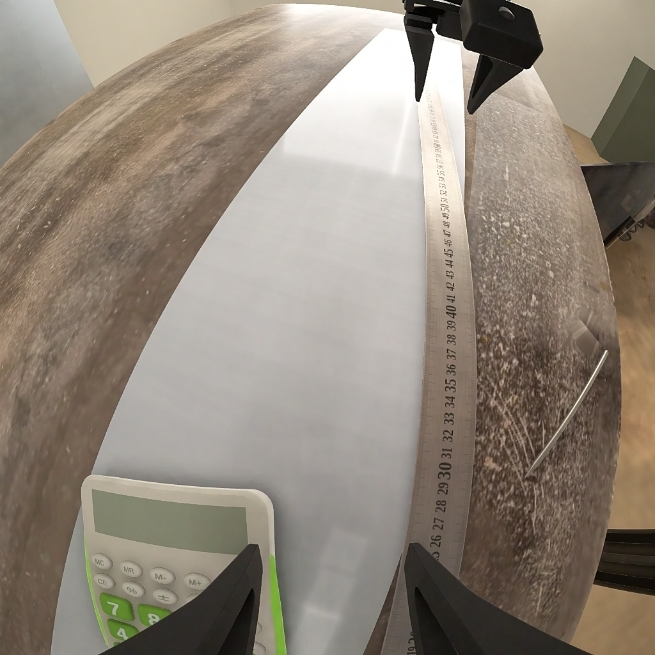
Operator: Estimate the distance between the camera and the steel ruler at (451,350).
(A) 15 inches
(B) 4 inches
(C) 8 inches
Robot: (C) 8 inches
Operator: What is the direct line distance between the steel ruler at (451,350) and the thin grey metal rod at (559,432)?
(A) 4 inches
(B) 2 inches
Robot: (A) 4 inches
Operator: Okay, the thin grey metal rod at (559,432) versus the spot at (428,134): which one's closer to the camera?
(A) the spot at (428,134)
(B) the thin grey metal rod at (559,432)
Robot: (B) the thin grey metal rod at (559,432)
Operator: From this vantage point, how far off is the spot at (370,144)?
(A) 11 inches
(B) 8 inches
Robot: (A) 11 inches
Operator: I'd like to know how much farther the spot at (448,158) is than the spot at (348,405) from where the camera is.
(A) 2 inches
(B) 4 inches
Robot: (B) 4 inches
